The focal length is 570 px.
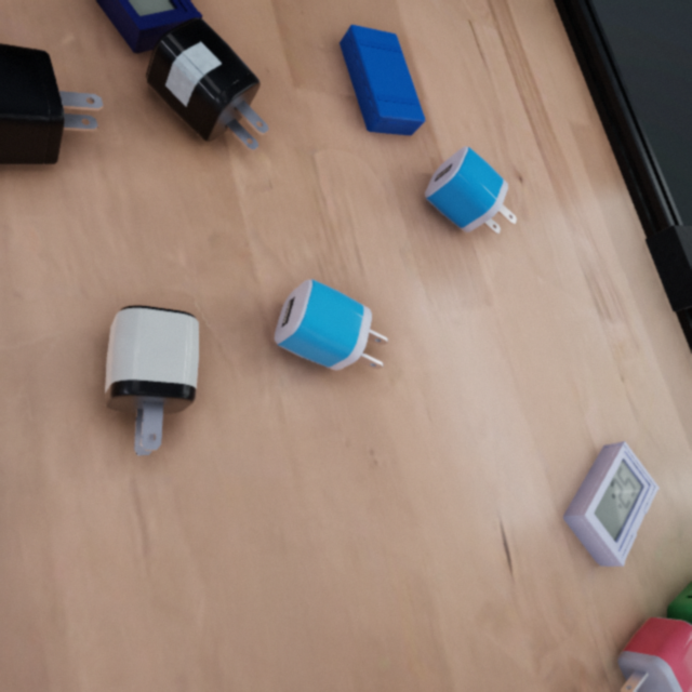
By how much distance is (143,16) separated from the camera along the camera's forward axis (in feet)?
0.829

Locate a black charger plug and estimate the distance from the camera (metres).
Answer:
(203,56), 0.239 metres

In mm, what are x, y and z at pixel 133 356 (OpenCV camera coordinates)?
(-71, 3, 189)

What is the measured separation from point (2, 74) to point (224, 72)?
8.5 centimetres

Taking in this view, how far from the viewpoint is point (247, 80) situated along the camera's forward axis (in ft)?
0.811

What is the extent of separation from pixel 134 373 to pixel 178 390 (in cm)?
1.5

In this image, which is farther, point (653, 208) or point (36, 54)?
point (653, 208)

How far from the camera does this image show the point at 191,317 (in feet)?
0.671

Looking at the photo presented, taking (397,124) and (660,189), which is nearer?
(397,124)

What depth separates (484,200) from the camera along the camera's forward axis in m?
0.308

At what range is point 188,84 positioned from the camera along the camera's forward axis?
9.39 inches

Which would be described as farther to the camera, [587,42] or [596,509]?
[587,42]

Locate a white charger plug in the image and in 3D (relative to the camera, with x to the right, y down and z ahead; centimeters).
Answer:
[147, 354], at (-6.7, 0.3, 19.1)

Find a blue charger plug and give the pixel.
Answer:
(321,311)

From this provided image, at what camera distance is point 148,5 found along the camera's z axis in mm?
258

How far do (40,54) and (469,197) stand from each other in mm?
206

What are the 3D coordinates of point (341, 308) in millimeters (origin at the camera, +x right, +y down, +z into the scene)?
(-2, -16, 238)

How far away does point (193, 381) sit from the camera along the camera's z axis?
0.199 m

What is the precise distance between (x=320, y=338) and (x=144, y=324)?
2.76 inches

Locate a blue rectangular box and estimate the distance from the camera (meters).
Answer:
[389, 83], 0.321 meters

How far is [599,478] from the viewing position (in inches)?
12.26
